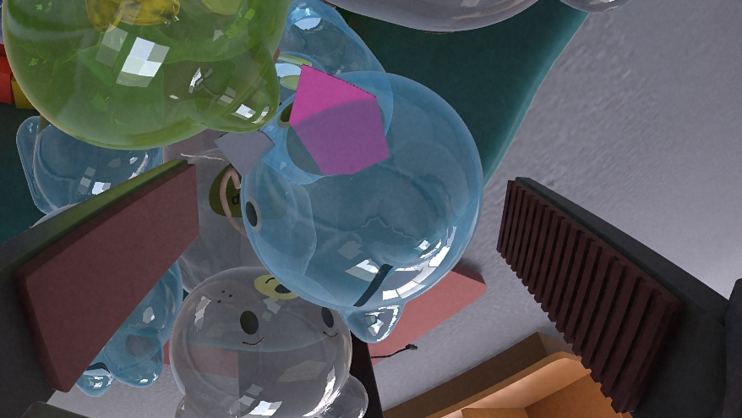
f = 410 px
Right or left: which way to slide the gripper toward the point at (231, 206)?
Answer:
Going by the photo, left.
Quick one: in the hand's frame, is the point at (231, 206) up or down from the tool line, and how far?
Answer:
It's 20 millimeters down.
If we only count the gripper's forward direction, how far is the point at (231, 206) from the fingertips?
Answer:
50 millimeters or so.
